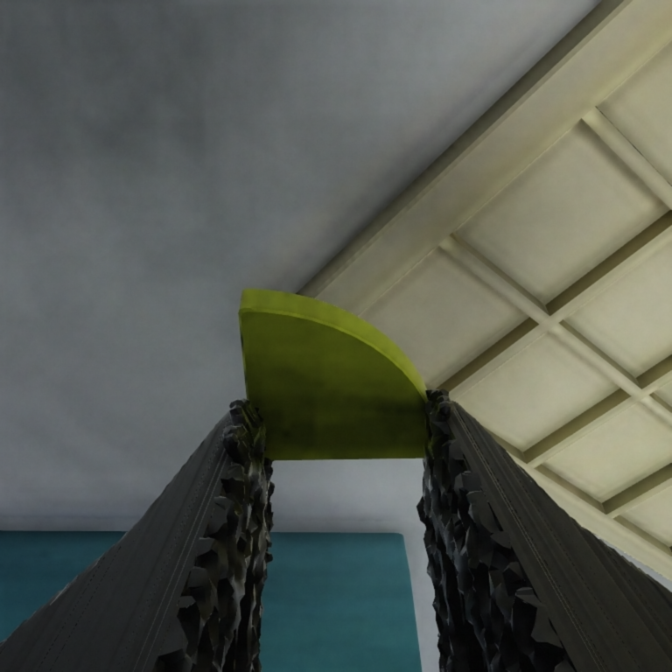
the yellow quarter circle tile at <307, 397> depth from viewpoint - 9.3 cm
the spot at pixel <240, 36> depth from viewpoint - 10.5 cm
the spot at pixel <208, 79> depth from viewpoint - 10.9 cm
the spot at pixel <506, 555> depth from viewpoint - 6.3 cm
the spot at pixel <620, 435> depth from viewpoint - 16.0 cm
the spot at pixel <359, 142> depth from viewpoint - 11.7 cm
